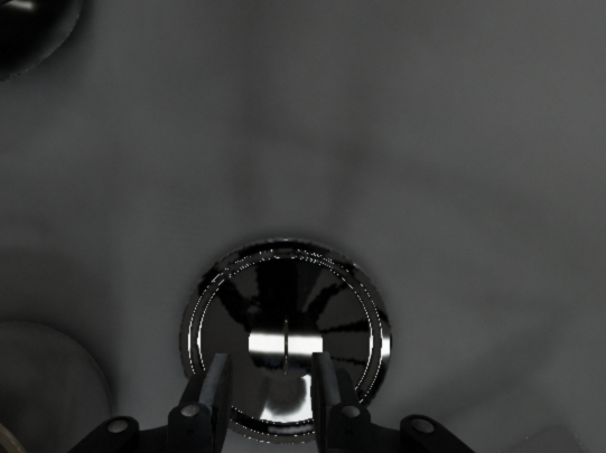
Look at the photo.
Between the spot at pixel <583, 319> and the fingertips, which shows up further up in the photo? the spot at pixel <583, 319>
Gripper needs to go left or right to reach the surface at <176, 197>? left
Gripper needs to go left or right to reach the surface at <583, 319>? right
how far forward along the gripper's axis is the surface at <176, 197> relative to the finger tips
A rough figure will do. 0.03 m
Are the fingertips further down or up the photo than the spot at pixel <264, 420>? up
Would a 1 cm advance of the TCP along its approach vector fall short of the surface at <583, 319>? yep
